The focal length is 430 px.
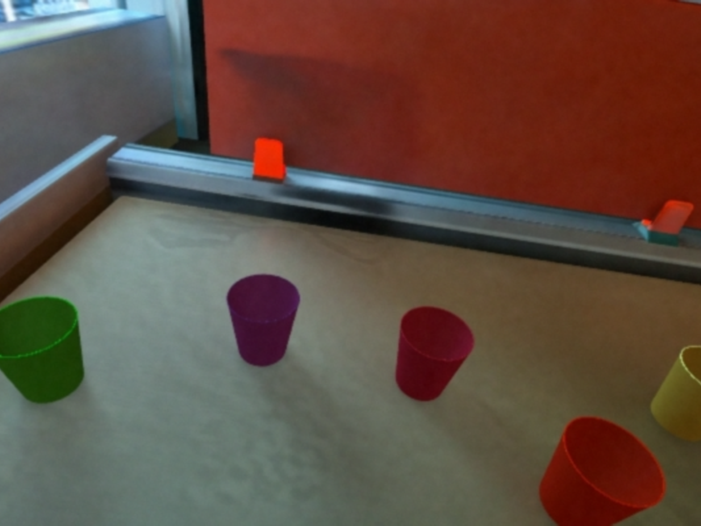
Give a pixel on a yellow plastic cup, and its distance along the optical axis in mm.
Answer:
(699, 404), 467 mm

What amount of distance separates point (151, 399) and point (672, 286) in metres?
0.830

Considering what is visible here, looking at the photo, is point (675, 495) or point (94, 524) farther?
point (675, 495)

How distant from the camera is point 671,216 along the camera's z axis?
749mm

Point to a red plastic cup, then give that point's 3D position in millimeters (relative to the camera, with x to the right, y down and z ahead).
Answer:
(596, 468), at (236, 198, 423)

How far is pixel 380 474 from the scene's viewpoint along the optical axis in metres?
0.417

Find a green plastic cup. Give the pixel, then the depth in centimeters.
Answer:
(17, 337), 42.3 centimeters

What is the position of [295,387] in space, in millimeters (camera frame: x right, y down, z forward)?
(-63, 140, 481)

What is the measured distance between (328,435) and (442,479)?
0.389 feet

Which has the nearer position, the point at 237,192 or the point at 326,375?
the point at 326,375

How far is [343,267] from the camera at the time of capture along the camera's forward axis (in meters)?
0.672

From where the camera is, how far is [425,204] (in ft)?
2.526

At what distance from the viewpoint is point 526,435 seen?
0.476 meters

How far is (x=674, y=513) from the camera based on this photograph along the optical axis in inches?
16.95

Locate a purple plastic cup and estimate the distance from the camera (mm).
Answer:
(268, 303), 519 mm

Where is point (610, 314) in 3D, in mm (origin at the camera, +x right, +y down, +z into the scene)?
(395, 79, 671)

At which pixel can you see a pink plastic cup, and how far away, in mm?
(435, 330), 509 mm

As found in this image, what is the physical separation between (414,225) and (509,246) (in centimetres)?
17.5

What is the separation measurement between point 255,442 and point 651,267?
74.8 centimetres

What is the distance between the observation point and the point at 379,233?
784 mm

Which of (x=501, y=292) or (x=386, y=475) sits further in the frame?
(x=501, y=292)

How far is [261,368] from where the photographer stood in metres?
0.495
